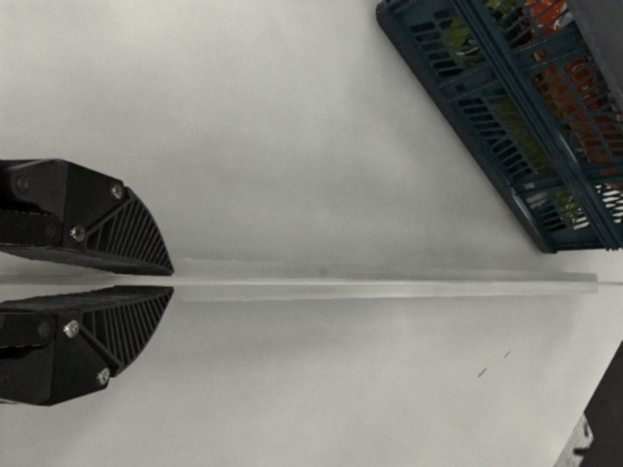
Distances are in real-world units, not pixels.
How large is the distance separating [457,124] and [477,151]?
3.2 centimetres

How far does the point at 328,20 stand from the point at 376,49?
0.156 ft

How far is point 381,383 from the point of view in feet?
1.06

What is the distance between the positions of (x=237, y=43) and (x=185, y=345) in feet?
0.61

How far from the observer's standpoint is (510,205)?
42.4 cm

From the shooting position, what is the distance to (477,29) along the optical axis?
309mm

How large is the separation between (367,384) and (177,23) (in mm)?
265

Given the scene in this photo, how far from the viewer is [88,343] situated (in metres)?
0.14

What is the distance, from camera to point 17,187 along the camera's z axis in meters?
0.10

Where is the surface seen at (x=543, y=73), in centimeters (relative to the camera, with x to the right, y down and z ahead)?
(18.5, -12.8, 35.6)

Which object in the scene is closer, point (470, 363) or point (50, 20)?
point (50, 20)

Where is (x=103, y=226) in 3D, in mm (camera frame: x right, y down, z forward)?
(-68, -2, 145)

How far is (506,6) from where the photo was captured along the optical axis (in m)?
0.38

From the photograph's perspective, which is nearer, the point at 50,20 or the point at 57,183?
the point at 57,183

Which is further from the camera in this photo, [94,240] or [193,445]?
[193,445]

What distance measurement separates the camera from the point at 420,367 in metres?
0.35

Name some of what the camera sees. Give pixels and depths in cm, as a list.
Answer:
- dark blue crate [597, 20]: 26.8 cm

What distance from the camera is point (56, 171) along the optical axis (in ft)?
0.39
